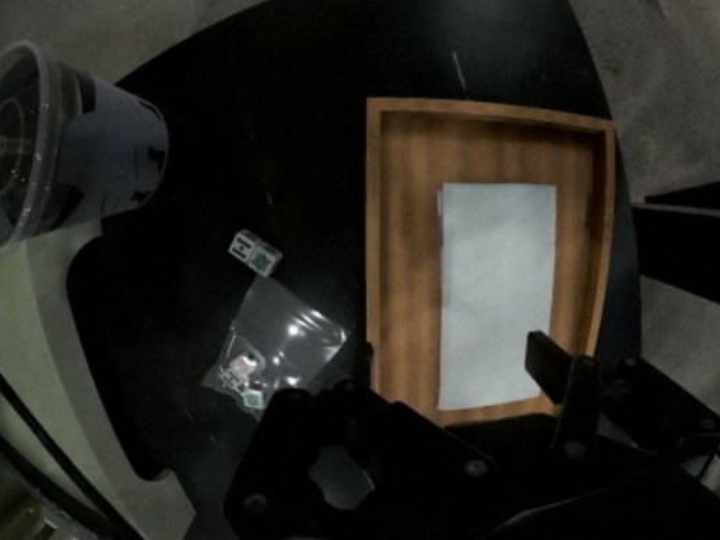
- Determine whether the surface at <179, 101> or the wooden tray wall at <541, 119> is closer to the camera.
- the wooden tray wall at <541, 119>
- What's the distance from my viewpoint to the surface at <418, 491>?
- approx. 0.068 meters
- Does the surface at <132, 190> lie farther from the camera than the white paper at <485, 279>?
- nope
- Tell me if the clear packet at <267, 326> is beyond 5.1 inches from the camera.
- yep
